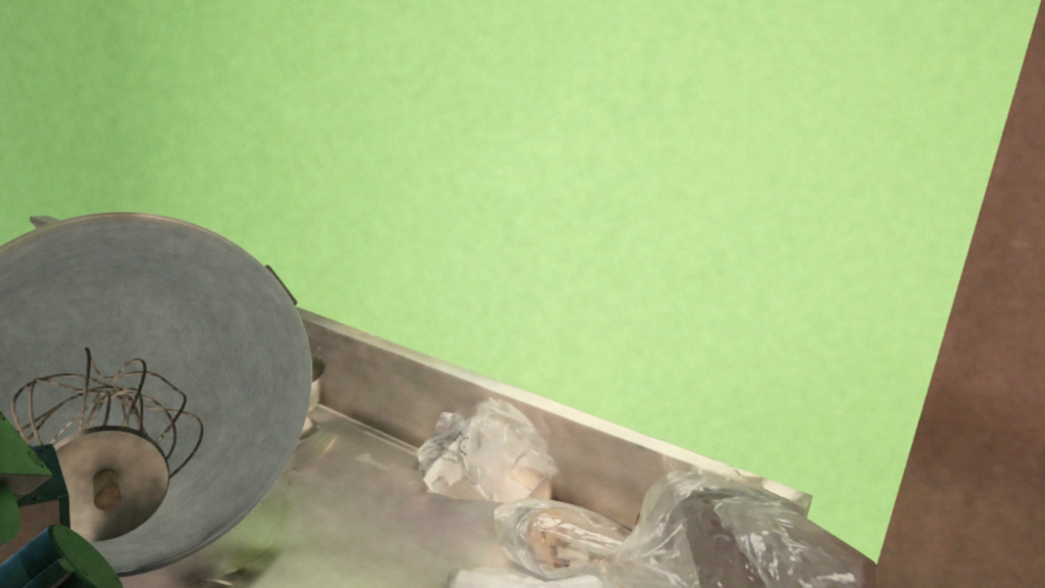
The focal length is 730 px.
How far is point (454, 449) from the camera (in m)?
1.05
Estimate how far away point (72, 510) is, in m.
0.74
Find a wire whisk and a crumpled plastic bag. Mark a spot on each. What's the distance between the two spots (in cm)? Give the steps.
Wire whisk: at (133, 485), depth ≈ 76.6 cm
Crumpled plastic bag: at (458, 460), depth ≈ 103.7 cm
Difference in the image plane ≈ 32.0 cm
Depth difference = 103.7 − 76.6 = 27.1 cm
Total distance = √(difference in the image plane² + depth difference²) = √(32.0² + 27.1²) = 41.9 cm
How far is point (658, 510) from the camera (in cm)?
85.2
